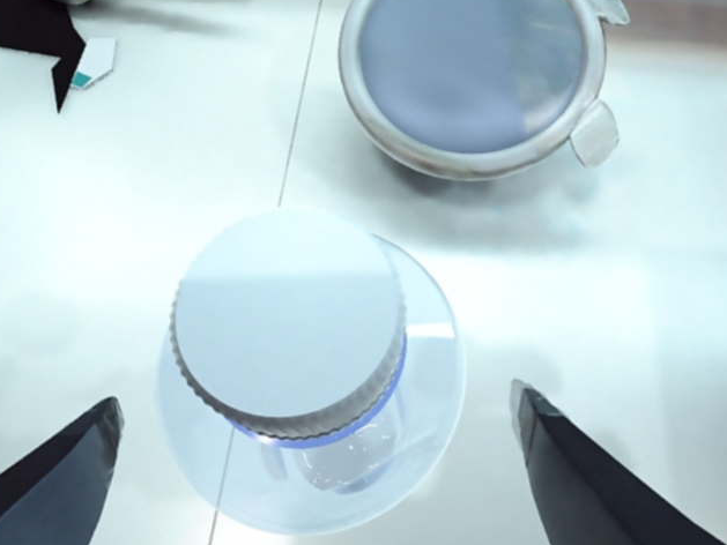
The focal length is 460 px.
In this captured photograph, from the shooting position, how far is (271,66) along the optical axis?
384 millimetres

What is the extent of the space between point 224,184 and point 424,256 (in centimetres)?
15.4

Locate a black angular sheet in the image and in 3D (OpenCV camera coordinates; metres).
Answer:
(20,21), at (-0.287, -0.212, 0.397)

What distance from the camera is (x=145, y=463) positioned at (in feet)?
0.88

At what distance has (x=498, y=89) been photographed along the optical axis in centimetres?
27.2

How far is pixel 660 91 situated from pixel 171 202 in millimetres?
405

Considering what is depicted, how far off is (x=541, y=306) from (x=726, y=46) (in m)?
0.33

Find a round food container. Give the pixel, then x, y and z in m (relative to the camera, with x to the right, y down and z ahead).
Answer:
(483, 17), at (0.075, -0.160, 0.279)

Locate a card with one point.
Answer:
[94, 60]

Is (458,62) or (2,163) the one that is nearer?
(458,62)

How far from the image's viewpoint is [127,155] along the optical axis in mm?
349

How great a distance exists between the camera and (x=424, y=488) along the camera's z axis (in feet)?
0.86

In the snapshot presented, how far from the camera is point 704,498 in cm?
25.8

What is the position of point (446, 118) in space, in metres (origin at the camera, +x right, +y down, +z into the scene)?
(0.050, -0.094, 0.273)

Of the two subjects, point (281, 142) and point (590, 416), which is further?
point (281, 142)

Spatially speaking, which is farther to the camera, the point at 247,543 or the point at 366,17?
the point at 366,17

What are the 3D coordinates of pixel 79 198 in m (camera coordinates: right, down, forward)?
(-0.198, -0.053, 0.335)

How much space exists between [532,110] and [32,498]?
0.28 m

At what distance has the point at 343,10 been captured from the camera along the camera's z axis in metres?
0.41

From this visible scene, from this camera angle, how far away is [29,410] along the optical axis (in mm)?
280
